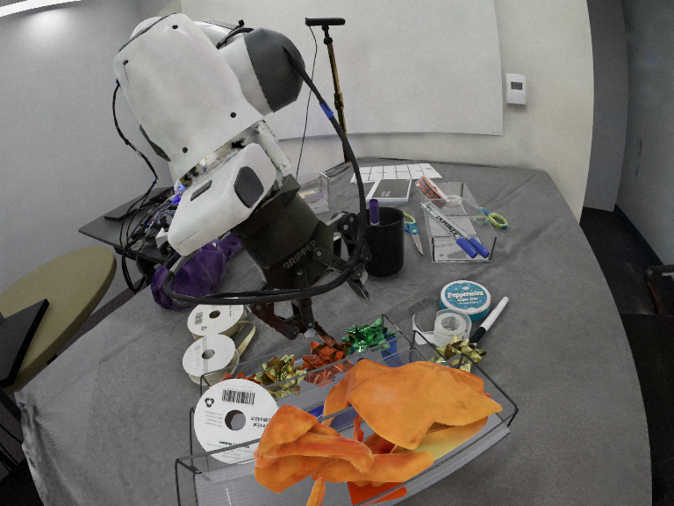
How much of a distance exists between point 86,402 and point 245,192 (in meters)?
0.447

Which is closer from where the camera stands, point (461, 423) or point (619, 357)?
point (461, 423)

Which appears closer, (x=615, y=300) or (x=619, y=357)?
(x=619, y=357)

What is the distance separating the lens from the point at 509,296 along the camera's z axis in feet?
1.385

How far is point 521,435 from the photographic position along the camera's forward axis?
22.9 centimetres

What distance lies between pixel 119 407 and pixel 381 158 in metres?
1.335

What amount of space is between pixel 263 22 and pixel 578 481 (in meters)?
1.901

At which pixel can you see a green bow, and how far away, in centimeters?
(358,336), 35.6 centimeters

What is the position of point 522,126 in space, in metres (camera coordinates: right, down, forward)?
(0.744, -0.509, 0.961)

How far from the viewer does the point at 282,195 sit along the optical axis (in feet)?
0.741

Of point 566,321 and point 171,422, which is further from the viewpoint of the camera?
point 566,321

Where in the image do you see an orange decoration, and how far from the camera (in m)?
[433,398], 0.164 m

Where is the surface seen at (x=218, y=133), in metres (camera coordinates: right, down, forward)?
(-0.083, -0.083, 0.187)

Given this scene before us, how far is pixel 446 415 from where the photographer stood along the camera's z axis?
0.152 m

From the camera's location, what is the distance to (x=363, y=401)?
177 millimetres

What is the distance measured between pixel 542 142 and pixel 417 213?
736 mm

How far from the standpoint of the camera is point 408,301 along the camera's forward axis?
437 millimetres

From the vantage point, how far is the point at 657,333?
490 millimetres

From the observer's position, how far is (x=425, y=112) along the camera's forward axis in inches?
44.76

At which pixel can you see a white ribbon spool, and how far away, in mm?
(202,359), 364 mm
